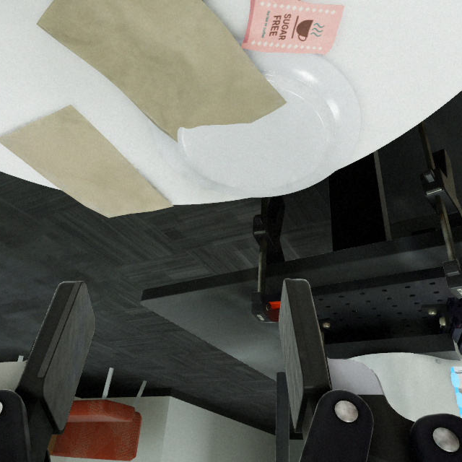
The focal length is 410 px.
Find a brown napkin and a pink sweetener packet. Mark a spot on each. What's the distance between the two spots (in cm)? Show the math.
Brown napkin: at (217, 75), depth ≈ 30.8 cm
Pink sweetener packet: at (303, 32), depth ≈ 28.1 cm
Offset in the image plane ≈ 6.3 cm
Depth offset = 30.8 − 28.1 = 2.7 cm
Distance = √(offset in the image plane² + depth offset²) = √(6.3² + 2.7²) = 6.9 cm
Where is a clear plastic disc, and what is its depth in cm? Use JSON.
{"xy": [325, 138], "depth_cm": 35.2}
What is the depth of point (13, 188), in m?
1.700
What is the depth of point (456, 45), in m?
0.284
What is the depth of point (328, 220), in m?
1.702
